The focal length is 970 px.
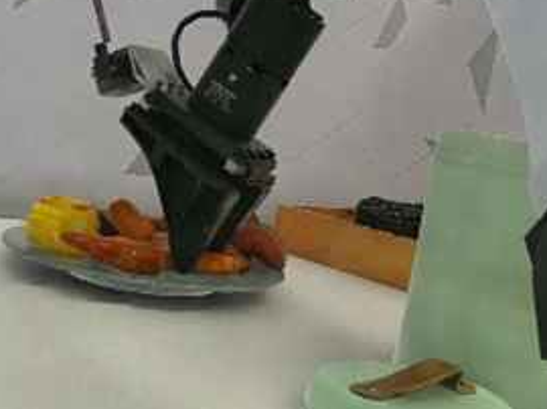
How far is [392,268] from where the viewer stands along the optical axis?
0.92 metres

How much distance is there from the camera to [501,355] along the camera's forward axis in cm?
55.0

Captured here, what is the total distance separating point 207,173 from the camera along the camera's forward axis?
0.69m

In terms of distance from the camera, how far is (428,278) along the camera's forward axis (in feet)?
1.89

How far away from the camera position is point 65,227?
70.0 cm

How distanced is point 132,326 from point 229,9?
257 millimetres

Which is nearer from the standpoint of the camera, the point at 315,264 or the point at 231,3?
the point at 231,3

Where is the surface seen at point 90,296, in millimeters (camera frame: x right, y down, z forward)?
(-130, 65, 683)

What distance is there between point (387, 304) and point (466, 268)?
28.6cm

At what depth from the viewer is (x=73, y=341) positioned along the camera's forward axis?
1.853 ft

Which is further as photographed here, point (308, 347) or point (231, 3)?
point (231, 3)

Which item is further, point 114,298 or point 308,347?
point 114,298

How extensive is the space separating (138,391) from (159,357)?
0.224 feet

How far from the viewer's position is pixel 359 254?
946mm

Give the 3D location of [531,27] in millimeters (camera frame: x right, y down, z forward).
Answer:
(87, -60, 330)

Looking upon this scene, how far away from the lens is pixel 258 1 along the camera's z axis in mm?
681

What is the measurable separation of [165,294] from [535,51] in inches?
17.65
